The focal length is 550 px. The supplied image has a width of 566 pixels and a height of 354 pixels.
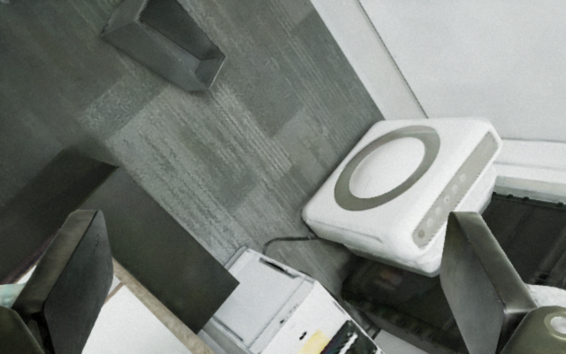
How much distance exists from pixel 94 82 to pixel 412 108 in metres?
1.031

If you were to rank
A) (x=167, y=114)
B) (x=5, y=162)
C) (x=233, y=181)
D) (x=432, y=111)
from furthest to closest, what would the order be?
(x=432, y=111)
(x=233, y=181)
(x=167, y=114)
(x=5, y=162)

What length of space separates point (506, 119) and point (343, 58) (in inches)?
20.16

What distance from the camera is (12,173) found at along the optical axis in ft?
4.123

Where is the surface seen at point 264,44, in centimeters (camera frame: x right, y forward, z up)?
(-5.1, 155.1, 37.1)

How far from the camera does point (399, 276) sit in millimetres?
1635

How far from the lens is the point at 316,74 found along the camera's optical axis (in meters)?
1.649

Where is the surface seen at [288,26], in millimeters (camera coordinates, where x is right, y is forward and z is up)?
(16, 1584, 429)

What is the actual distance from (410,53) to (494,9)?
36.6cm

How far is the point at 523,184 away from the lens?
1547mm

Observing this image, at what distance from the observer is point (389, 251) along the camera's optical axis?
1346mm

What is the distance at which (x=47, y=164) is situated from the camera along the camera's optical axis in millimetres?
1292

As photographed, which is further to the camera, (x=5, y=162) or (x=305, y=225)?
(x=305, y=225)

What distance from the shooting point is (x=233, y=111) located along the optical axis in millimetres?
1523

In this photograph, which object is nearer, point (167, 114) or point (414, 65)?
point (167, 114)

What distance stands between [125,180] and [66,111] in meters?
0.501

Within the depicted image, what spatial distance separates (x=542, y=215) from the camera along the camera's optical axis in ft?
4.876
